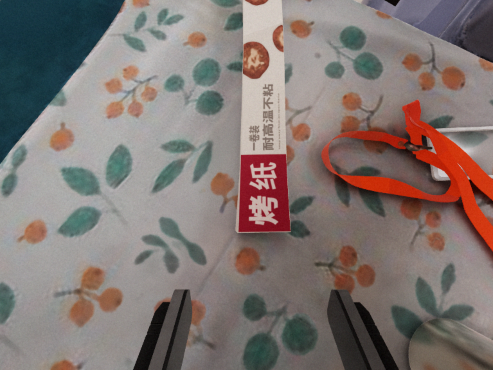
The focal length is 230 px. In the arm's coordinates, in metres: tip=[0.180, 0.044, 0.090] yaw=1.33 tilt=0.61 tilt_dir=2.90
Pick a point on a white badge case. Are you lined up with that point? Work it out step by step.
White badge case: at (490, 142)
Going straight down, the gripper lands at: (253, 260)
Gap right in the picture ≈ 0.255 m
Gap up in the picture ≈ 0.121 m
Picture right, in the arm's axes = (cos(yaw), sin(yaw)) = (cos(1.33), sin(1.33)) = (0.238, 0.971)
Picture up, in the arm's axes = (-sin(yaw), cos(yaw)) = (-0.971, 0.238)
Move = gap right · picture right + gap up · picture up = 0.255 · (0.238, 0.971) + 0.121 · (-0.971, 0.238) = (-0.057, 0.276) m
Goal = tip + move = (0.180, 0.044) + (-0.057, 0.276) = (0.123, 0.320) m
Distance to move = √((-0.057)² + 0.276²) = 0.282 m
Lined up (within 0.02 m)? 0.282 ≥ 0.02, so no
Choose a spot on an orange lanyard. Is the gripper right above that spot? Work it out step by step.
Orange lanyard: at (445, 161)
Going straight down, the gripper lands at: (253, 260)
Gap right in the picture ≈ 0.192 m
Gap up in the picture ≈ 0.098 m
Picture right, in the arm's axes = (cos(yaw), sin(yaw)) = (cos(1.33), sin(1.33)) = (0.238, 0.971)
Picture up, in the arm's axes = (-sin(yaw), cos(yaw)) = (-0.971, 0.238)
Move = gap right · picture right + gap up · picture up = 0.192 · (0.238, 0.971) + 0.098 · (-0.971, 0.238) = (-0.049, 0.210) m
Goal = tip + move = (0.180, 0.044) + (-0.049, 0.210) = (0.131, 0.254) m
Distance to move = √((-0.049)² + 0.210²) = 0.216 m
Lined up (within 0.02 m)? 0.216 ≥ 0.02, so no
